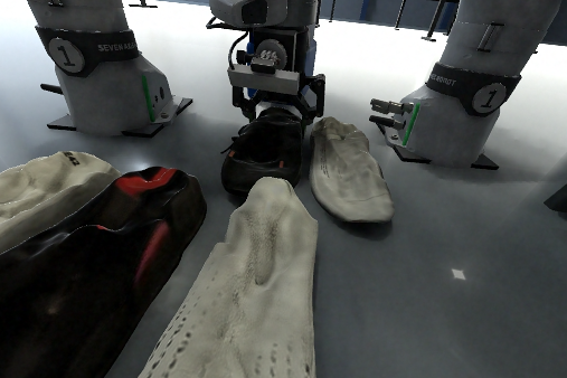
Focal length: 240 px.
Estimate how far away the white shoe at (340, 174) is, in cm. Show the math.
Actual span ≈ 9.6 cm
Opposite edges: (309, 187), (376, 161)
Span in the image = √((376 − 309)² + (187 − 161)²) = 72 px
Depth = focal length × actual span / span in the image = 240 × 9.6 / 72 = 32.0 cm
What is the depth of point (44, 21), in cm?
30.9
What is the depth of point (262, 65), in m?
0.26
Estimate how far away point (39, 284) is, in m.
0.15
